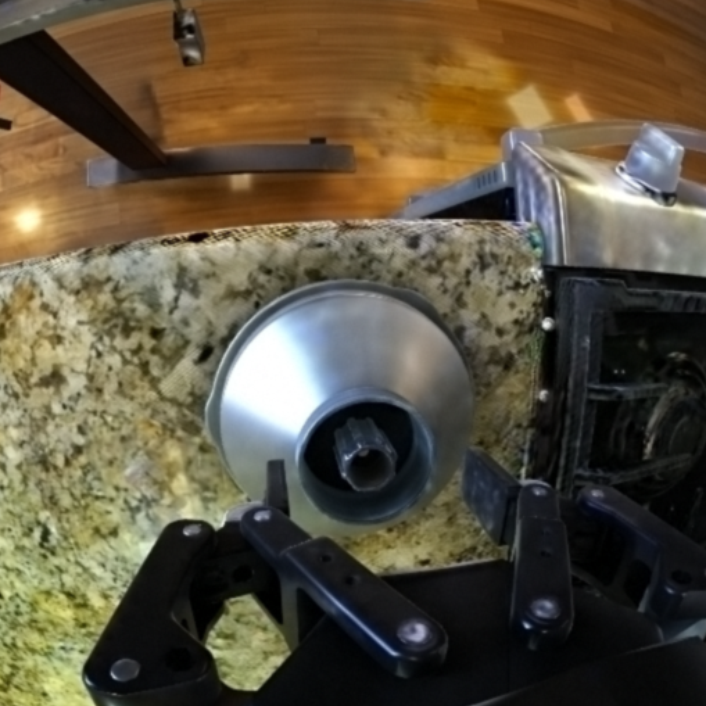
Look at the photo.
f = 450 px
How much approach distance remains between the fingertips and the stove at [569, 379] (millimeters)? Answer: 66 mm
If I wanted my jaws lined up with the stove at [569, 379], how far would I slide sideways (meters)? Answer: 0.132 m right
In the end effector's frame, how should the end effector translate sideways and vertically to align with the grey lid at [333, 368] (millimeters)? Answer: 15 mm left / 35 mm up
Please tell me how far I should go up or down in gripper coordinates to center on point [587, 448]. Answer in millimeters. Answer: 28 mm down
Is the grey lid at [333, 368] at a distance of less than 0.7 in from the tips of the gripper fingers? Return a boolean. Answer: False
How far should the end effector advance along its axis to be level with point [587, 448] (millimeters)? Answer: 68 mm
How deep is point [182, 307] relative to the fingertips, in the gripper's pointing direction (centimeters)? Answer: 8.8 cm
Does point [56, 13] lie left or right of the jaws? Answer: Left
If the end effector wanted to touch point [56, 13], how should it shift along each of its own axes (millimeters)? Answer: 198 mm left / 278 mm up / 119 mm forward
